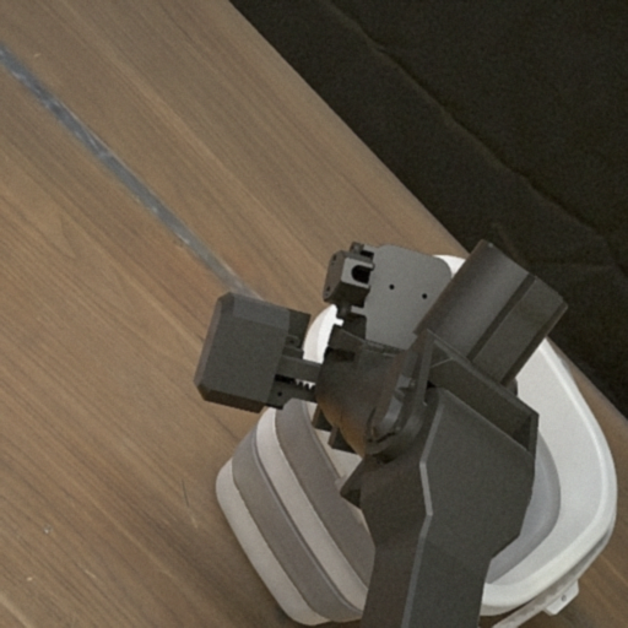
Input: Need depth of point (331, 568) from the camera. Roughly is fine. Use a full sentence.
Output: The distance between the lens and point (331, 568) is 1.0 metres.
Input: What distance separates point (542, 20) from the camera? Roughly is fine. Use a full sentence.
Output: From where the picture was taken, point (542, 20) is about 1.3 metres away.
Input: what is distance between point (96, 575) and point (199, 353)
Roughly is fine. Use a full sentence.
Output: From point (96, 575) to point (199, 353) it is 0.2 metres.
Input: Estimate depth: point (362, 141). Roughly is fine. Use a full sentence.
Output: Point (362, 141) lies at roughly 1.4 metres from the camera.
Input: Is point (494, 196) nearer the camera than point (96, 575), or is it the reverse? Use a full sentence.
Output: Checking point (494, 196) against point (96, 575), the one with less depth is point (96, 575).
